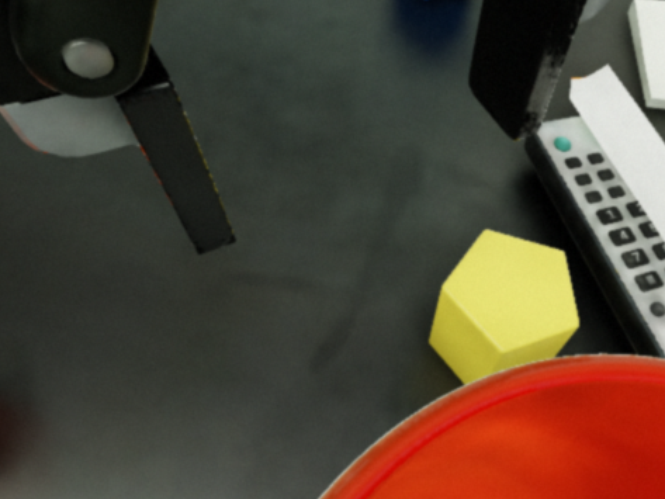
what depth is the yellow pentagonal block seen at x=513, y=295 at
(Unit: millimetres) Digits only.

142

checking depth order, point x=622, y=376 or point x=294, y=495 nearer the camera?

point x=622, y=376

camera to point x=14, y=412 distance pls
(Unit: millimetres) Digits only.

178

Depth reading at point x=537, y=405? (Unit: millimetres) Digits only.

60

Which is nearer in depth, point x=294, y=266 or point x=660, y=395?

point x=660, y=395

Kindly provide the distance between point x=294, y=266 and the yellow pentagonal block seen at x=513, y=295. (Unit: millimetres) Digits only.

86

What's the range from the camera to point x=97, y=411? (Unit: millimetres) Digits only.

176

